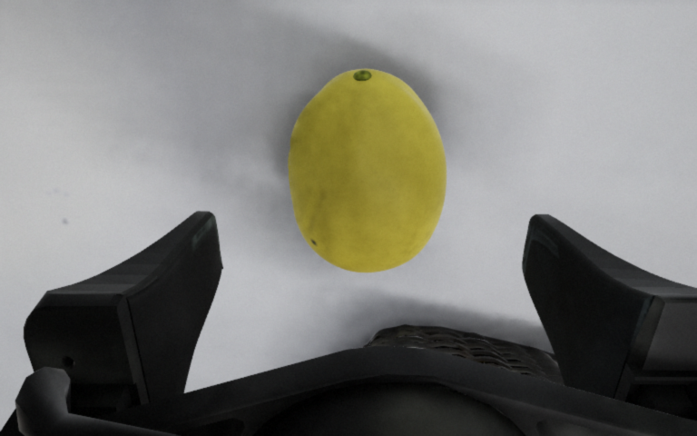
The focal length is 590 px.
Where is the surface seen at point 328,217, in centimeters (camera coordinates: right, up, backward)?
(-0.7, 0.0, -21.3)

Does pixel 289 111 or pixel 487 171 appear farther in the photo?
pixel 487 171

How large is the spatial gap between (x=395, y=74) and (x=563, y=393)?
0.163 meters

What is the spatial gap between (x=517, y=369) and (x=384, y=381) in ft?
0.818

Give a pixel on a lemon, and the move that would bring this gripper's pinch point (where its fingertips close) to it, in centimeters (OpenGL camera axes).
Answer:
[358, 171], offset (-0.4, 2.5, -0.9)

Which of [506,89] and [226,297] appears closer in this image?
[506,89]

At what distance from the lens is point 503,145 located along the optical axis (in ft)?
0.863

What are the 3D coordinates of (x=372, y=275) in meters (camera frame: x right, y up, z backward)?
(0.013, -0.030, -0.314)

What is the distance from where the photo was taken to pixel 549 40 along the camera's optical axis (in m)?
0.232

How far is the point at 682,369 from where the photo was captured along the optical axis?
0.406 feet

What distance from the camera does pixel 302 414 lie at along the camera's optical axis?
0.096m

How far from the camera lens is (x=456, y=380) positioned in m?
0.097

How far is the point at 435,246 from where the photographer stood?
301 mm

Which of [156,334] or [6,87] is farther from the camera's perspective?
[6,87]

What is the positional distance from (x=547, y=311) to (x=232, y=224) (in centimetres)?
16.6

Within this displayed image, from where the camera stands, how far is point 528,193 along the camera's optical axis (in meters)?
0.280

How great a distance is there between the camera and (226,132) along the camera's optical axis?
0.838ft

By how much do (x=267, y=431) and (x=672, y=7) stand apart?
218 millimetres
